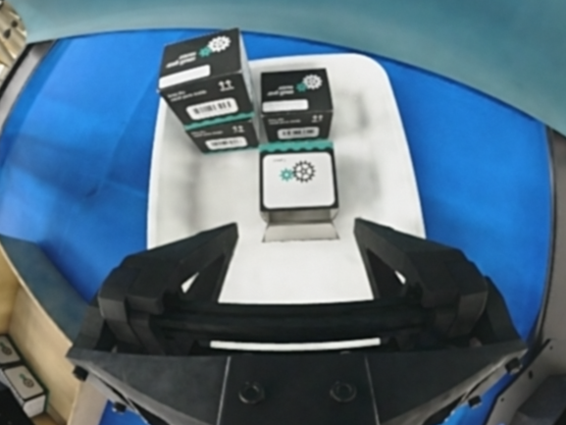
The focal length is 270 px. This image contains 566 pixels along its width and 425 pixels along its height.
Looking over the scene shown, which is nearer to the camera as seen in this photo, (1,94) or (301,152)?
(301,152)

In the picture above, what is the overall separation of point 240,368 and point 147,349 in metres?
0.059

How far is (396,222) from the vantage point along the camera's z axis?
0.214 metres

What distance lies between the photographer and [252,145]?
0.815 feet

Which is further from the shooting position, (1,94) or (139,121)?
(1,94)

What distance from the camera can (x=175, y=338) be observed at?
0.279ft

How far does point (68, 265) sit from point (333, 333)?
320mm

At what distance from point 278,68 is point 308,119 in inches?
2.85

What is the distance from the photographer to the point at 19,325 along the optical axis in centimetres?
23.4

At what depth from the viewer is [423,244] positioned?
9.8 cm

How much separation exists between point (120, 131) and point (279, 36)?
23.0 cm

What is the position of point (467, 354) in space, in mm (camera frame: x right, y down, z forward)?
(48, 38, 54)

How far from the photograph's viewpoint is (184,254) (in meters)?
0.096

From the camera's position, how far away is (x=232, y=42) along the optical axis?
15.6 cm

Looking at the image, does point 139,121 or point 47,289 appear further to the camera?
point 139,121

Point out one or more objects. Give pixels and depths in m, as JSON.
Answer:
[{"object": "black box", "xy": [286, 210], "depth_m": 0.196}]

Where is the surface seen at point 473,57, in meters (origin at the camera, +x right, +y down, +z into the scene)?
(0.220, -0.177, 0.224)

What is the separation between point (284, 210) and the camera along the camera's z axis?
0.642ft
